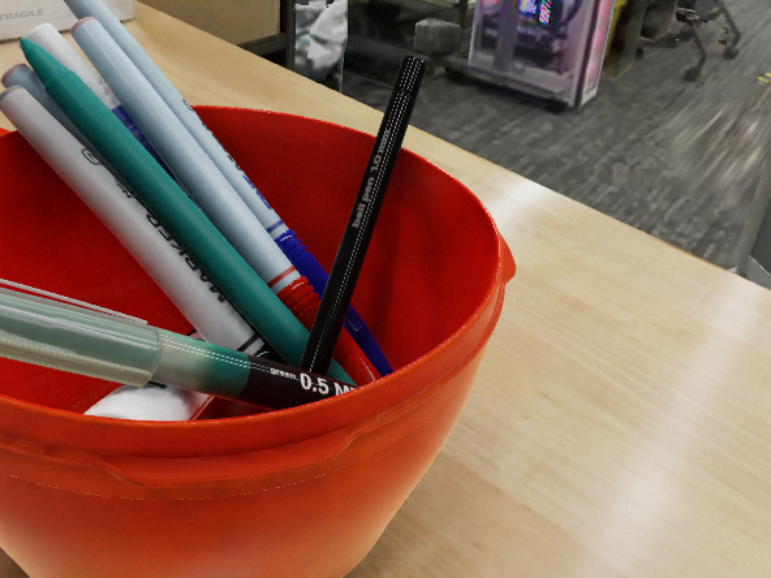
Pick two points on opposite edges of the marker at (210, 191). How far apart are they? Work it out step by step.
True size ≈ 8.8 cm
Edge pixels: (77, 21), (285, 286)
Size in the image = √((285 − 77)² + (286 − 21)²) = 337 px
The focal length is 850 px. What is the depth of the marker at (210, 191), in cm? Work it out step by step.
Distance = focal length × true size / size in the image = 850 × 8.8 / 337 = 22.2 cm
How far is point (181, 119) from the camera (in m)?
0.234
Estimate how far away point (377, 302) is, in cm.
26.0
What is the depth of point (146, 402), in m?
0.163
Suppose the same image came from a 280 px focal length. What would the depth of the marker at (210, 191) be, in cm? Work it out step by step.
Distance = focal length × true size / size in the image = 280 × 8.8 / 337 = 7.3 cm
